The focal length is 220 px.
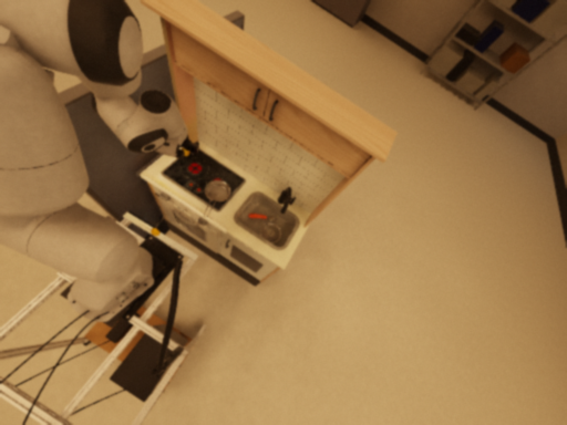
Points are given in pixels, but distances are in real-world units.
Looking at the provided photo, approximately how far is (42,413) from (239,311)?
2.880 feet

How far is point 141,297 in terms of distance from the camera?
0.680 m

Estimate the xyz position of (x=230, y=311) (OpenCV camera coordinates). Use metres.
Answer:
(-0.320, 0.604, 1.334)

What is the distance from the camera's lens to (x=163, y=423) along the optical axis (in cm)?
105.8

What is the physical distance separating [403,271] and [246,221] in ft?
4.905

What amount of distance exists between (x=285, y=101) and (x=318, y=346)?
142.4cm

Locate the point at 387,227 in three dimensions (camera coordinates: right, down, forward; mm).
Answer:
(918, 132, 1941)

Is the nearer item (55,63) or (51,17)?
(51,17)

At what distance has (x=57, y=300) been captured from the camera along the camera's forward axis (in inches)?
44.79

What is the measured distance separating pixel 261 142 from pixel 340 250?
1.202 metres

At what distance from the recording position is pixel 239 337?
1292 millimetres

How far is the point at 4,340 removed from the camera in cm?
102.9

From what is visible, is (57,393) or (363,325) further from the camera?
(363,325)

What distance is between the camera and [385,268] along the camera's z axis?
176.2cm

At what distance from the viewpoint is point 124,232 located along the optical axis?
402 mm

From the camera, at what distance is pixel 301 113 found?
545 mm

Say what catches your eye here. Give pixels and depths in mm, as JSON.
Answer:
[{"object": "silver pot", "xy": [222, 189], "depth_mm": 897}, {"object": "oven door", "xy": [183, 218], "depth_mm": 959}]

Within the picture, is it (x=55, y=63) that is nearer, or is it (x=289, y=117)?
(x=55, y=63)
